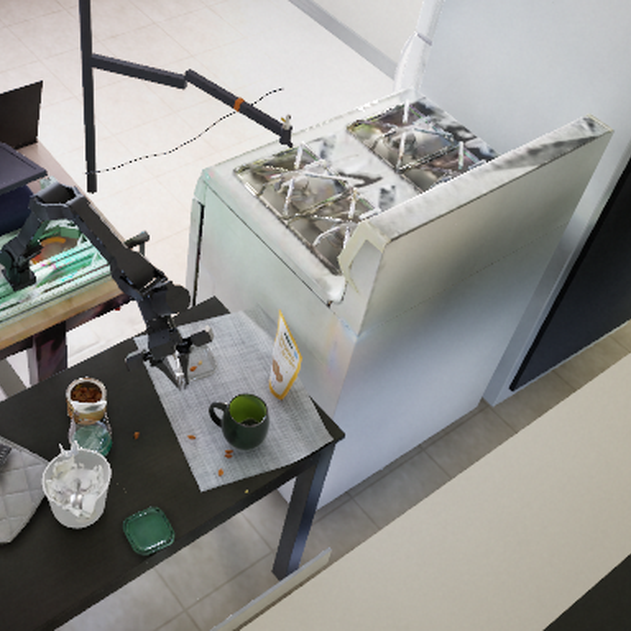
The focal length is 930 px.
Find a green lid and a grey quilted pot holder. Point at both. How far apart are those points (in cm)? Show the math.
Green lid: at (138, 531), depth ≈ 189.4 cm
Grey quilted pot holder: at (17, 485), depth ≈ 191.6 cm
Gap across the image ≈ 26.9 cm
Depth gap = 191.6 - 189.4 = 2.2 cm
Total distance = sqrt(gap across the image^2 + depth gap^2) = sqrt(26.9^2 + 2.2^2) = 27.0 cm
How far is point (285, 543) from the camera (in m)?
2.499
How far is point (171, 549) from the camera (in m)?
1.947
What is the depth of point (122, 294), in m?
2.396
